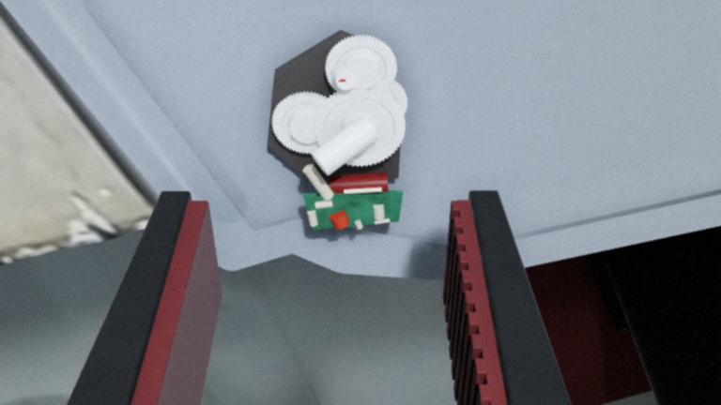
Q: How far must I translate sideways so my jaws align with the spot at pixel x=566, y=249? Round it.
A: Should be 5cm to the right.
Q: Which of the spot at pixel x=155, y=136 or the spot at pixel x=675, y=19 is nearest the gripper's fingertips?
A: The answer is the spot at pixel x=155, y=136.
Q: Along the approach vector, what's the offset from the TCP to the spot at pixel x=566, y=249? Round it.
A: Roughly 3cm ahead of the tips.
